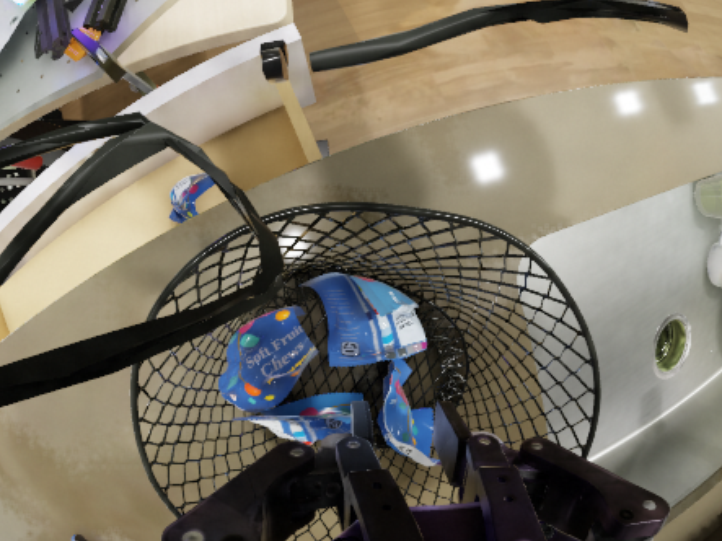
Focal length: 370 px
1. In the direction the gripper is pointing, how far off is pixel (66, 461)? Reply in plain English.
The forward offset of pixel (66, 461) from the gripper's fingertips along the gripper's pointing direction is 0.082 m.
2. Give the fingertip-relative position of the blue sachet at (406, 437), gripper frame. Reply in plain English.
Your fingertips get to the blue sachet at (406, 437) if you move the hand 0.009 m to the right, 0.026 m down and 0.030 m forward.
3. how far forward must the claw go to be level with pixel (44, 181)
Reply in plain English.
Looking down the gripper's axis, the fingertips are behind pixel (44, 181) by 0.124 m.
